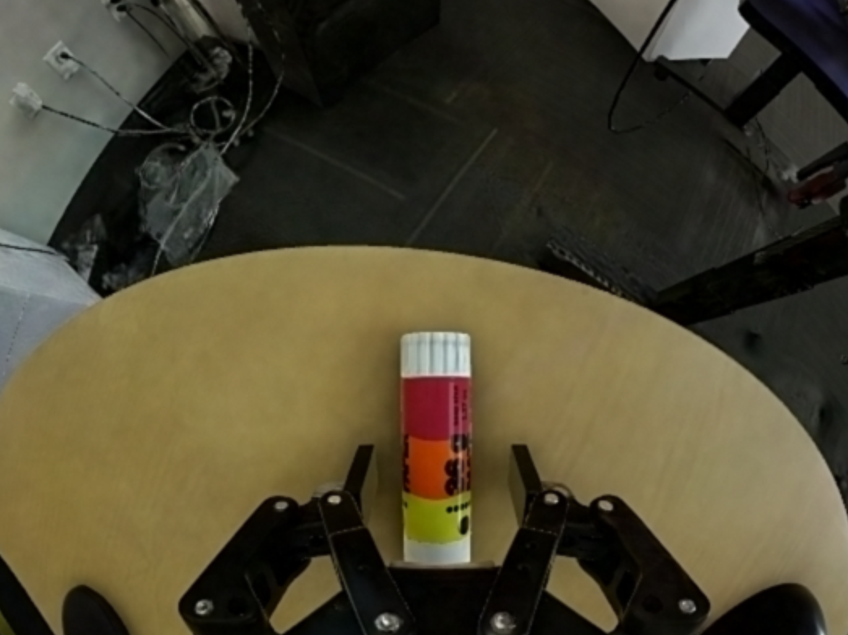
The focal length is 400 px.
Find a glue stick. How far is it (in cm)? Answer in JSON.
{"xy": [425, 468], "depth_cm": 15.1}
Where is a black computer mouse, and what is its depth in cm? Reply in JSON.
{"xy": [86, 627], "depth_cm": 14.5}
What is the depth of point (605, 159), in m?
0.956
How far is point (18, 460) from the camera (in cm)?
17.3
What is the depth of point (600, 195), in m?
0.947
